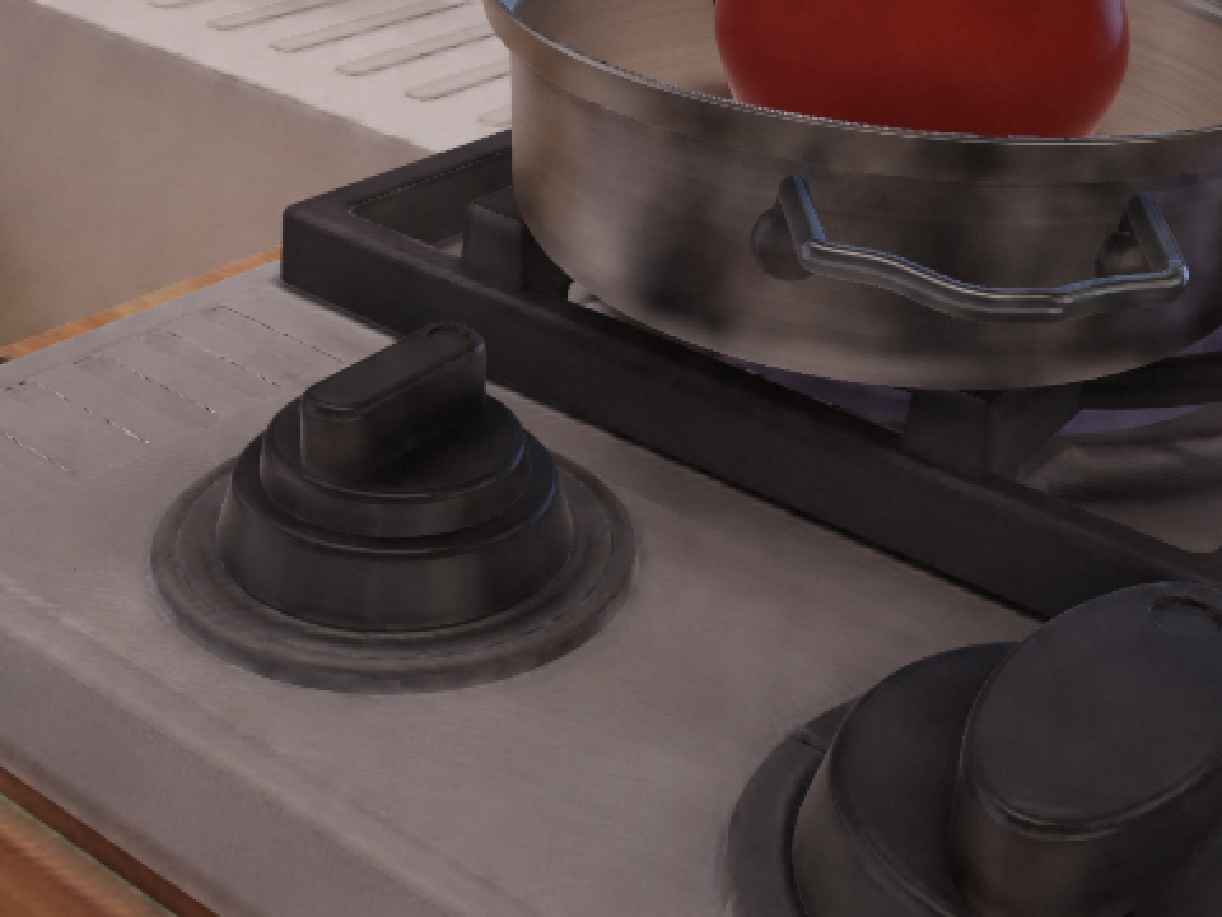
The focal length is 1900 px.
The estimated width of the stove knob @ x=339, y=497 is 1.3 in.
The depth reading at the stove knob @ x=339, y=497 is 7.1 in.
